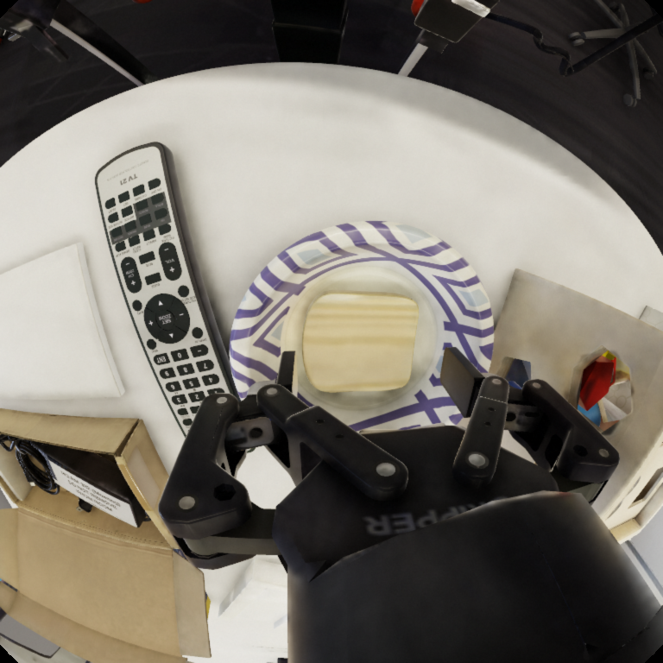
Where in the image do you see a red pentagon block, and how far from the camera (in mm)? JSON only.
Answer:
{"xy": [600, 373], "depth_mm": 125}

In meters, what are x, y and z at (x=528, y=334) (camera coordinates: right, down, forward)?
(0.121, 0.002, 0.167)

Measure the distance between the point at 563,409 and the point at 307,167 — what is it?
17.2cm

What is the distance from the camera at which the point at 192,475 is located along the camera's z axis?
0.07 meters

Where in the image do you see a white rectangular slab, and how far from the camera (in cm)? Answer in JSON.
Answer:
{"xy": [44, 325], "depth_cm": 17.0}

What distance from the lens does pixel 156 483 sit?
0.21 m

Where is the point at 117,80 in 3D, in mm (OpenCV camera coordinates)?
(-711, -835, 633)

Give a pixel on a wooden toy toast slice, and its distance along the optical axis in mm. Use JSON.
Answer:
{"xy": [345, 332], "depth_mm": 185}

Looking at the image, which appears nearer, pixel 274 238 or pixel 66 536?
pixel 274 238

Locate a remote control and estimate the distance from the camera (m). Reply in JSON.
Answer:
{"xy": [154, 260], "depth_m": 0.151}

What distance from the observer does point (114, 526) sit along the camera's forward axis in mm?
221

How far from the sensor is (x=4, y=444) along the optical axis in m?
0.20

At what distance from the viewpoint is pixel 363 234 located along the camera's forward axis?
13.9 centimetres

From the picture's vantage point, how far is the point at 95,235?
0.16 meters

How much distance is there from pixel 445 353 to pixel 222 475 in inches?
5.06

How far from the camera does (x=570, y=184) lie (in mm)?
167

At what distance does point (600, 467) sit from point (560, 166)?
0.673 feet

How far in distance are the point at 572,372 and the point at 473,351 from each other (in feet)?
0.20

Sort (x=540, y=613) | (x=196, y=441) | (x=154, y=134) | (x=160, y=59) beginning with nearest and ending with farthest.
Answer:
(x=540, y=613) < (x=196, y=441) < (x=154, y=134) < (x=160, y=59)

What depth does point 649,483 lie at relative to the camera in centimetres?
12.8

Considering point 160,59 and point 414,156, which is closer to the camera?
point 414,156
